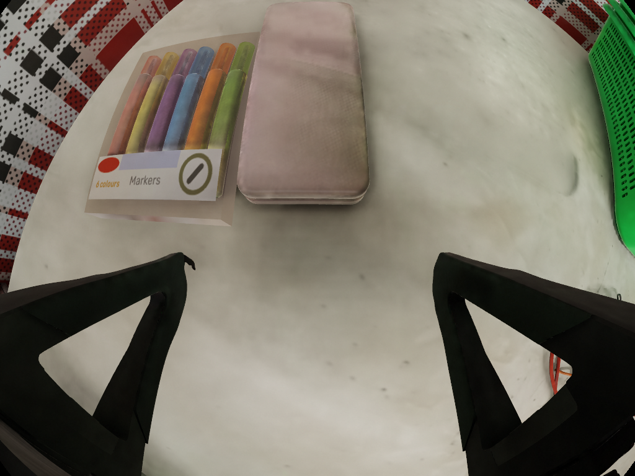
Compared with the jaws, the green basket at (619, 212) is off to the right.
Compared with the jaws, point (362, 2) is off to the right.
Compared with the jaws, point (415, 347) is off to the right.
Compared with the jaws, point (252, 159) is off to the left.
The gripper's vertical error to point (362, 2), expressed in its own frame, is 15.5 centimeters up.
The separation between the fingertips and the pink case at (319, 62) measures 12.9 centimeters.
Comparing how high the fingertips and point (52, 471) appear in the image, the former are higher.
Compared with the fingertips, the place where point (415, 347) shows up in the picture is lower.
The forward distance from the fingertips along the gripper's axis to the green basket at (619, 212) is 5.7 centimeters.
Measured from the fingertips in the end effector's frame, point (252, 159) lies 2.8 centimeters to the left, 2.4 centimeters up and 6.2 centimeters forward.
